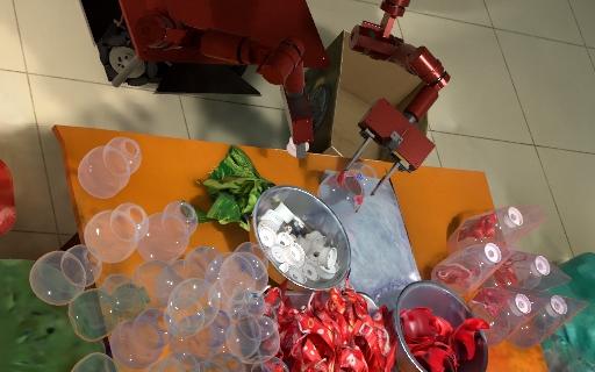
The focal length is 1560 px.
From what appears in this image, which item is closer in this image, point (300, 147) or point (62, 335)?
point (62, 335)

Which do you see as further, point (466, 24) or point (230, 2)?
point (466, 24)

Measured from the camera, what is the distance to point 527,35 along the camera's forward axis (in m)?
4.87

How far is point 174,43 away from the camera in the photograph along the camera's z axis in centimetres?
323.9

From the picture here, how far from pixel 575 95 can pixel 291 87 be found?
183.2 cm

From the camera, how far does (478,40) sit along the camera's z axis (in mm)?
4708

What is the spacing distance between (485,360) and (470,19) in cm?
157.5

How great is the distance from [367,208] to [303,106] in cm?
40.2

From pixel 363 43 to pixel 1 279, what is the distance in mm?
1185

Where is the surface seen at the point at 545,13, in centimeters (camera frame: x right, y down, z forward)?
(79.3, -55.1, 500.0)

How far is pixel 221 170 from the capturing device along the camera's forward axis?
3377mm

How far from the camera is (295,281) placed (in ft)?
10.66

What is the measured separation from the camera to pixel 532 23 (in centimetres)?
492.6

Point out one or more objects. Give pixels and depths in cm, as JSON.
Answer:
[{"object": "empty clear bottle", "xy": [47, 276], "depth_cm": 287.8}, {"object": "red strap", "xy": [293, 336], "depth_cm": 316.0}, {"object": "wrapped bottle", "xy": [480, 263], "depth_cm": 346.4}]

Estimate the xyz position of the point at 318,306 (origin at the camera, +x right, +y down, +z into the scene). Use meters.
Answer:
(0.045, 0.252, 3.280)

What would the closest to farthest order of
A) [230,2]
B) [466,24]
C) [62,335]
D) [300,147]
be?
[62,335], [300,147], [230,2], [466,24]

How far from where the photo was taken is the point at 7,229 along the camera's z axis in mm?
3078

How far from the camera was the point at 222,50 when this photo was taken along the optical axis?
320.9 cm
